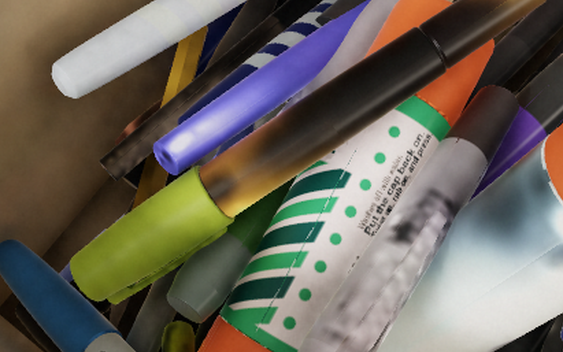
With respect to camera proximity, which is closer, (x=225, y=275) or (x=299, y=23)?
(x=225, y=275)

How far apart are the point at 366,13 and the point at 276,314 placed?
0.255ft

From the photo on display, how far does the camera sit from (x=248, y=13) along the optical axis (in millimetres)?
193

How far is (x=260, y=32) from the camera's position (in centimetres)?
18.5

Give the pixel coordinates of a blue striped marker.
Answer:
[45, 293]

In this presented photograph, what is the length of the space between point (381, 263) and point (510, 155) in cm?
5.1

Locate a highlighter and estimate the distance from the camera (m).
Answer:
(326, 110), 0.137 m

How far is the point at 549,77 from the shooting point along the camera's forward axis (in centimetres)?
15.8

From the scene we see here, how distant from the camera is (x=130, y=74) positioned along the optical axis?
0.653 feet

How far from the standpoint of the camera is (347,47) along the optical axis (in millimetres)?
165

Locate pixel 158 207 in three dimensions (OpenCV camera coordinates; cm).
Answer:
(-2.6, 0.7, 14.2)

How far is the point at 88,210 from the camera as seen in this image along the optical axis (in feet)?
0.70

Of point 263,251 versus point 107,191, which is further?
point 107,191

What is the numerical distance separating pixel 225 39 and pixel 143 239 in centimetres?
7.4

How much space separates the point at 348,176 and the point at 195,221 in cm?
3.4

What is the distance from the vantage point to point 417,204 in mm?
133

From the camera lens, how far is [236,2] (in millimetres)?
169

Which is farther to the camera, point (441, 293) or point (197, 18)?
point (197, 18)

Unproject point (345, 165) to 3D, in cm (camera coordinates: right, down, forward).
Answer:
(1.4, -0.2, 14.5)
